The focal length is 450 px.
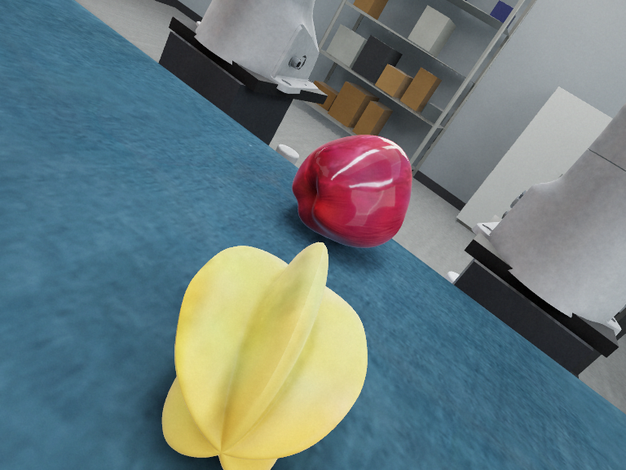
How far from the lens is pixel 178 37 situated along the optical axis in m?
0.62

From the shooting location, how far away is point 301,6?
598mm

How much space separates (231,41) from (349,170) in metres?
0.39

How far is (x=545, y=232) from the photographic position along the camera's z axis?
463 mm

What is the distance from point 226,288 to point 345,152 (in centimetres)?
17.1

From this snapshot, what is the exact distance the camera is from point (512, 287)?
47.5 centimetres

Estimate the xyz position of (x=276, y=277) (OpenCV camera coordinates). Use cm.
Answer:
(-1.3, 1.6, 16.7)

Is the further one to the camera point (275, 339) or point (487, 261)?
point (487, 261)

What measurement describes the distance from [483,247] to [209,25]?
44.9 cm

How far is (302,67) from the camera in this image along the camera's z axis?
69.4cm

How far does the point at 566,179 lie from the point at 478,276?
13.5cm

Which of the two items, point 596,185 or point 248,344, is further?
point 596,185

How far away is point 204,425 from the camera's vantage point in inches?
4.82

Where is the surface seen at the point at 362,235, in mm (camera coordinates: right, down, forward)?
(33, 0, 303)

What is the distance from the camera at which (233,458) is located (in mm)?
126

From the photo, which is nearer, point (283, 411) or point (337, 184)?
point (283, 411)

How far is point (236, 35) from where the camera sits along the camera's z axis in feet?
1.92
